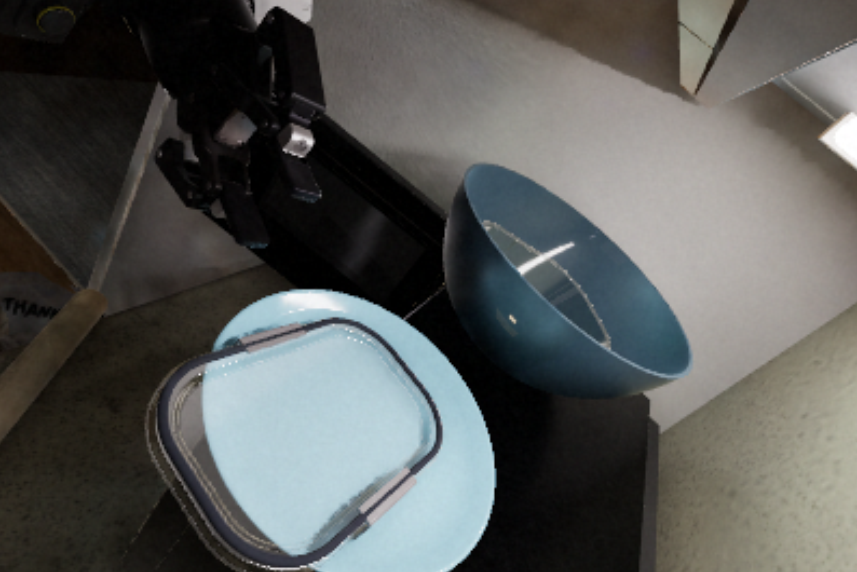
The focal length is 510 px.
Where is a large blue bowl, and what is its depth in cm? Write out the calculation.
Position in the image: (573, 365)
Endpoints: (453, 202), (644, 392)
Apparent size = sqrt((644 - 453)^2 + (392 - 202)^2) = 269 px
True size ≈ 23.6 cm
Depth = focal length * true size / apparent size = 510 * 23.6 / 269 = 44.7 cm
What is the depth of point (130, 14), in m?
0.324
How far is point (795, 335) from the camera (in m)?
0.629
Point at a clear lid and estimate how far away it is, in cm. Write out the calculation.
Position in the image: (344, 450)
Endpoints: (224, 347), (364, 530)
Apparent size = sqrt((364 - 224)^2 + (530 - 347)^2) = 230 px
True size ≈ 13.4 cm
Depth = focal length * true size / apparent size = 510 * 13.4 / 230 = 29.7 cm
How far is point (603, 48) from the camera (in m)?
0.633
